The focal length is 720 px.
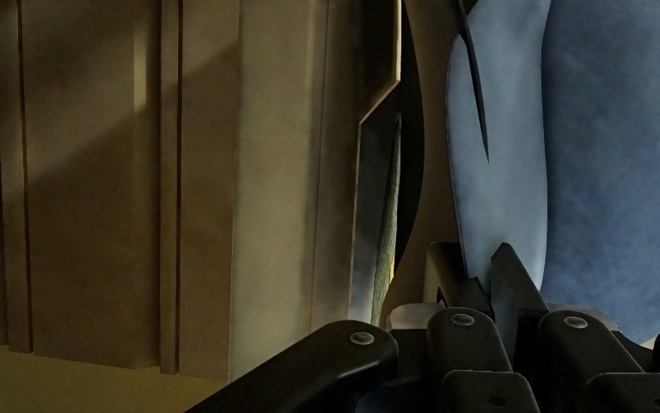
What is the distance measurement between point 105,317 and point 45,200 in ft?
0.36

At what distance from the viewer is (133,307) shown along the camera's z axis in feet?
1.99

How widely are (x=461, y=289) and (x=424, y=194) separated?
0.09 metres

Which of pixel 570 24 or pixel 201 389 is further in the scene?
pixel 201 389

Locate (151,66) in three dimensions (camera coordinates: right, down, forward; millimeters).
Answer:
(-141, -110, 571)

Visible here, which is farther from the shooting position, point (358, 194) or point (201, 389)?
point (201, 389)

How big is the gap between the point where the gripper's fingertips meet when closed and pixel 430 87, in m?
0.07

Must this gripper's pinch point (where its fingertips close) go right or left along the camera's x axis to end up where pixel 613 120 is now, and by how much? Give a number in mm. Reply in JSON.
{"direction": "right", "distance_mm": 45}

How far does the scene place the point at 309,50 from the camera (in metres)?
0.18

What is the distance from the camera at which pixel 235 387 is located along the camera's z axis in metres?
0.10

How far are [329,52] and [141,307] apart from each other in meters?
0.45

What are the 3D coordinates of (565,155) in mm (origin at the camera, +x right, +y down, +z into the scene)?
(65, -14, 198)

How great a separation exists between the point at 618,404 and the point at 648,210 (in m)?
0.12

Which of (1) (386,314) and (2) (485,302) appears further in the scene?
(1) (386,314)

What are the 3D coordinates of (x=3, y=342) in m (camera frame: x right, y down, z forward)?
(-0.295, 0.123, 0.650)

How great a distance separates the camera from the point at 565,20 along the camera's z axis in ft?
0.67

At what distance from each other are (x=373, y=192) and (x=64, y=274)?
368 mm

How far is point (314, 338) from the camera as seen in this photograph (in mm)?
117

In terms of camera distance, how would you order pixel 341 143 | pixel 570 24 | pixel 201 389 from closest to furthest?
pixel 570 24 → pixel 341 143 → pixel 201 389

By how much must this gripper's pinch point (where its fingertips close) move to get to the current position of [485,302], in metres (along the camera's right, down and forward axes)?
(-0.003, 0.001, -0.034)

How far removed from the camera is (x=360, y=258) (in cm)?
32.4

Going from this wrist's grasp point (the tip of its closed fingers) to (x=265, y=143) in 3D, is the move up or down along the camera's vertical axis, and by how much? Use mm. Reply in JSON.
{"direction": "up", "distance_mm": 33}

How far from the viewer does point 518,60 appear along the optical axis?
0.19 metres

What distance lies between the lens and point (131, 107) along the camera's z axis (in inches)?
22.50

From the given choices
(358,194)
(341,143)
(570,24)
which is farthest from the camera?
(358,194)

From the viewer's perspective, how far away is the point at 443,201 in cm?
20.8

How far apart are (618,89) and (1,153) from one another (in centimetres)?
53.8
